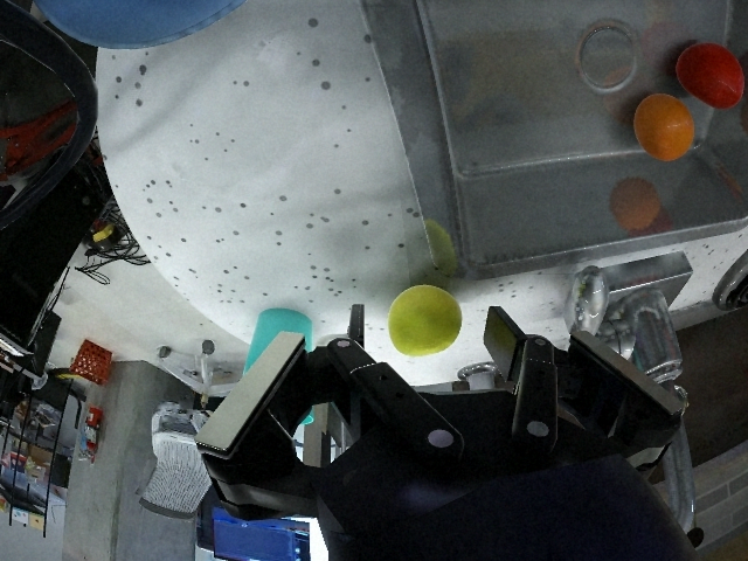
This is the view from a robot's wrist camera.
(1) Where is the spot at x=475, y=26 left-right relative to the gripper fingers, and how far? Reply in plain English.
Solution: It comes to 0.024m right.
(2) pointing at the spot at x=394, y=274: required horizontal and vertical move
Reply in plain English.
Solution: That's 0.015m left and 0.018m up.
(3) Distance from the end of the fingers to the spot at x=434, y=368, please. Reply in plain English.
Solution: Estimated at 0.141m.
(4) How much reach is still needed along the approach axis to get level with the spot at x=394, y=274? Reply in plain English.
Solution: Still 0.016m.
(5) How far must the end effector move forward until its tips are level with the spot at x=475, y=26? Reply in plain English.
Solution: Around 0.005m to go.
